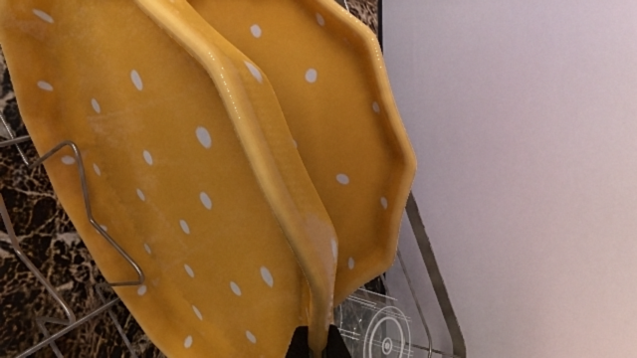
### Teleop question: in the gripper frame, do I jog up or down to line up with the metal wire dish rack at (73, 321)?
You'd move down.

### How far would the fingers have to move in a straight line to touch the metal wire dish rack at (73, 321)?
I estimate 11.5 cm.

